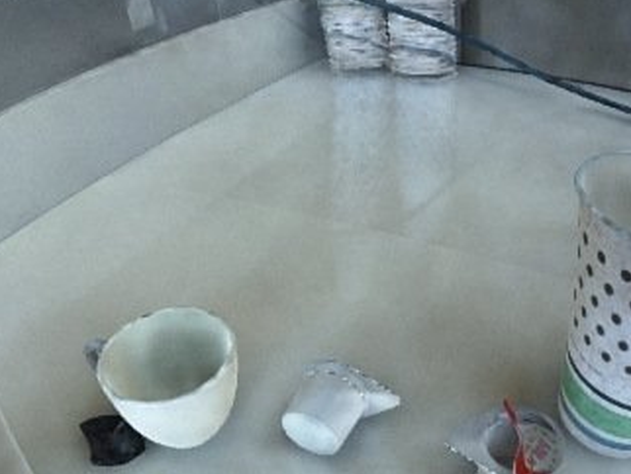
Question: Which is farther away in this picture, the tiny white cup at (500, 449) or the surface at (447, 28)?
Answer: The surface at (447, 28).

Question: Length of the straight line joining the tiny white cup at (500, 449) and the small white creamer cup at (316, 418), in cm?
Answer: 8.3 cm.

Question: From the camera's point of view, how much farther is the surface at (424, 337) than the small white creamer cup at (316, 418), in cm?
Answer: 7.7 cm.

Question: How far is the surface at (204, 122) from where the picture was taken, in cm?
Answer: 63.5 cm.

